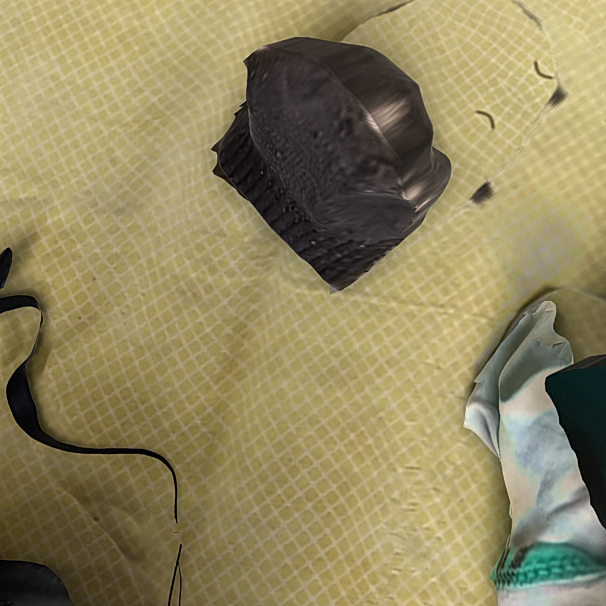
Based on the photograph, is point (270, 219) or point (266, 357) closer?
point (270, 219)

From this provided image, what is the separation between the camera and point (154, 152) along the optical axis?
214mm

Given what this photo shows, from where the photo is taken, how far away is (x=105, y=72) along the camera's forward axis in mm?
219

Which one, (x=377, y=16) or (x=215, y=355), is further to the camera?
(x=377, y=16)

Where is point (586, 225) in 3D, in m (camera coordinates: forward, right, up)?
(0.208, 0.110, 0.030)

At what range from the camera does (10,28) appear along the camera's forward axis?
22.2 centimetres

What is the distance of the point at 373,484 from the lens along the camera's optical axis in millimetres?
194

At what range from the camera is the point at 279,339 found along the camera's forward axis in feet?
0.662

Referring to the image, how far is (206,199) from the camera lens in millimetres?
211

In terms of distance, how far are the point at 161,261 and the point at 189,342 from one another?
0.110 ft

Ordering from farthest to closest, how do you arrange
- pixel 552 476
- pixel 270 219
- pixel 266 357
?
pixel 266 357 → pixel 270 219 → pixel 552 476

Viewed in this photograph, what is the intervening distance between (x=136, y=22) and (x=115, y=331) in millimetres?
129

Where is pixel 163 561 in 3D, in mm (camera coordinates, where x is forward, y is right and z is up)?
(190, -50, -92)

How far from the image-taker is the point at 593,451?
97mm

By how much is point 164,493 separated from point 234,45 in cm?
17.9

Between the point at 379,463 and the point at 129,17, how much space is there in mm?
206

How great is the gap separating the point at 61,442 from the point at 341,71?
0.158 metres

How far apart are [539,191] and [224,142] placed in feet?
0.405

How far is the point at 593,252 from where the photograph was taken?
206mm

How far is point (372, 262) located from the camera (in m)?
0.186

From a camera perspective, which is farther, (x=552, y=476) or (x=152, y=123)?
(x=152, y=123)

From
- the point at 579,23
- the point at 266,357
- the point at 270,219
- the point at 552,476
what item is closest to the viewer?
the point at 552,476

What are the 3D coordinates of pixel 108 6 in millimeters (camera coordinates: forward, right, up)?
(224, -81, 124)
